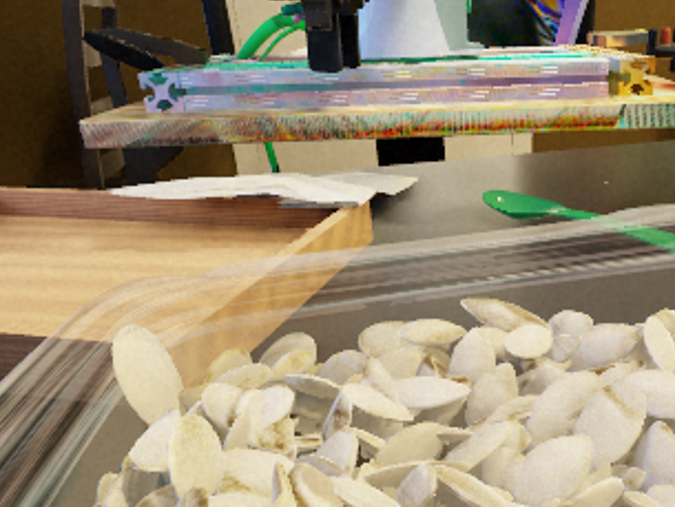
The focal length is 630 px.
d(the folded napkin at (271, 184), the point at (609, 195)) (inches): 9.1
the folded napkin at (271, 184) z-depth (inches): 14.4
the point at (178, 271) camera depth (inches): 13.2
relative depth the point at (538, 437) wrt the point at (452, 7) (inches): -21.6
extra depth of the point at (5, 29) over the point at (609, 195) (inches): 68.2
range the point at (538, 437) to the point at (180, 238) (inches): 11.8
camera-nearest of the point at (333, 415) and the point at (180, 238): point at (333, 415)
